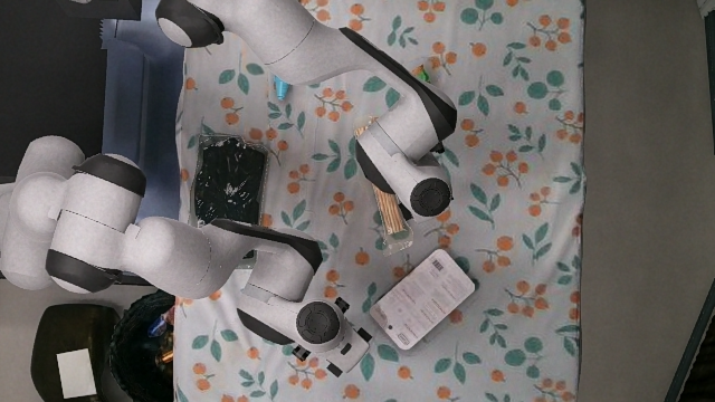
The estimated depth of the white flat package at (409,315) from the camera is 4.49 metres.
As the crow flies, the white card at (73,386) to the white flat package at (409,315) is 0.88 metres.
The actual distance between point (388,377) and point (429,245) is close to 0.25 metres.
Straight-line distance, point (378,251) to point (199,273): 0.69 metres.
